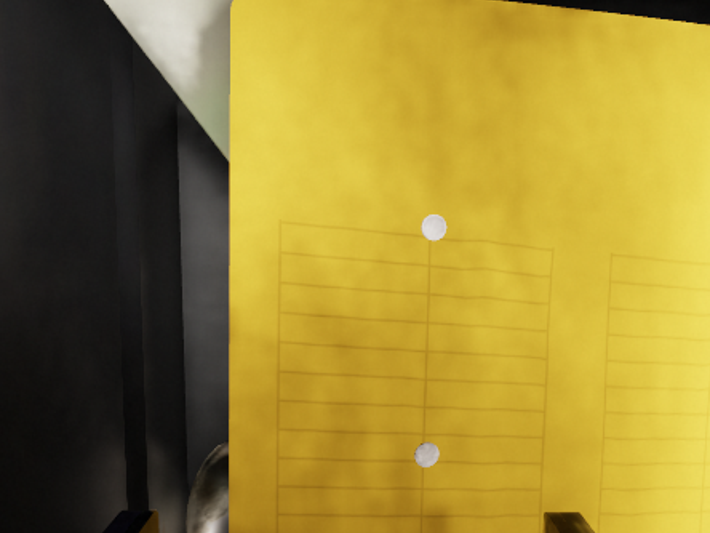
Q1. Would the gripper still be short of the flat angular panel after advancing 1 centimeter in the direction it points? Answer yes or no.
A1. Yes.

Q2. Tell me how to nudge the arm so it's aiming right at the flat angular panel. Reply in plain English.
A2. Move 5.5 centimeters to the left and 13.8 centimeters up.

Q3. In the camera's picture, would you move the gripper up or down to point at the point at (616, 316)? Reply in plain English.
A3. Up, in its own frame.

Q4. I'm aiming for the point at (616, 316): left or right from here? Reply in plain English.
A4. Right, judging by the image.

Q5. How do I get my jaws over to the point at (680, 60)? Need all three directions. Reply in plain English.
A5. The move is 11.4 centimeters to the right, 12.9 centimeters up and 5.8 centimeters forward.

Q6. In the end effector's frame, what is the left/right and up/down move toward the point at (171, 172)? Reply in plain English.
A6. That's 9.3 centimeters to the left and 9.7 centimeters up.

